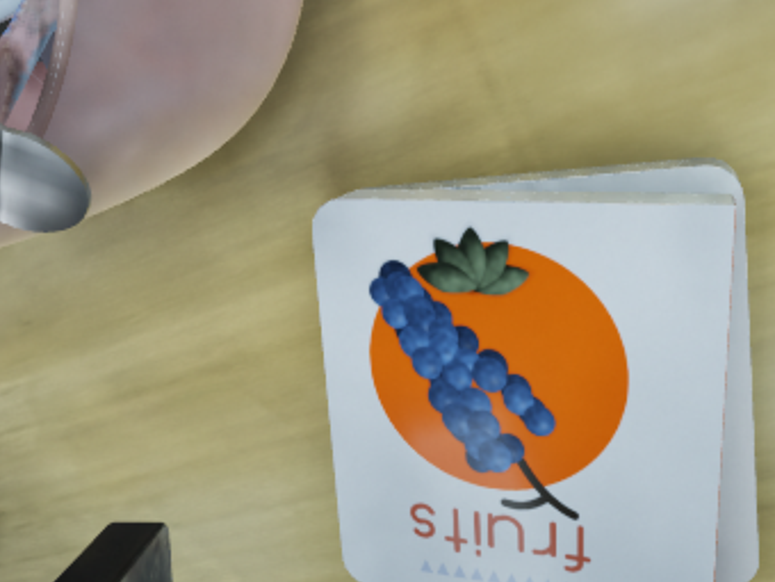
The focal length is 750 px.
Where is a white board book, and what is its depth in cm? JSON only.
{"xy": [466, 354], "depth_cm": 16.7}
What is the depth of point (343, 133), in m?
0.19
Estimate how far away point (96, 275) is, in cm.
22.6
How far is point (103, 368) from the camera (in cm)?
23.5
